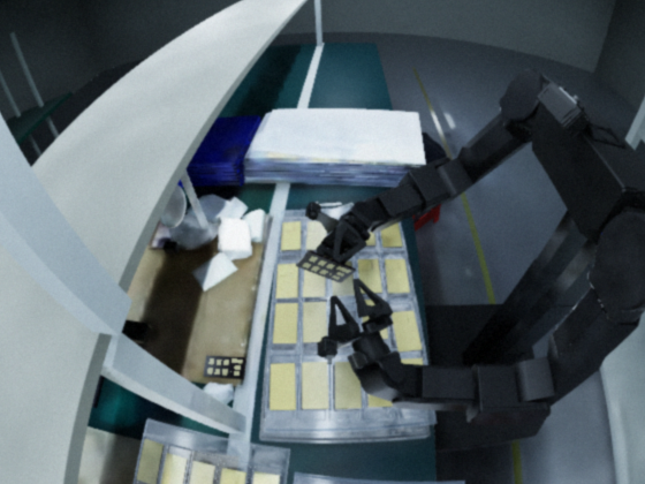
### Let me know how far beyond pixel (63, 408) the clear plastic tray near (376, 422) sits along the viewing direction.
14.1 inches

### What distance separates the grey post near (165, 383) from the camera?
14.1 inches

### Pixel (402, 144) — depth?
42.9 inches

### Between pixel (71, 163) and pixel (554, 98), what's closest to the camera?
Pixel (554, 98)

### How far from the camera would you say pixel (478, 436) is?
37.9 inches

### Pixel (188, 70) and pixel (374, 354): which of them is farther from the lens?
Pixel (188, 70)

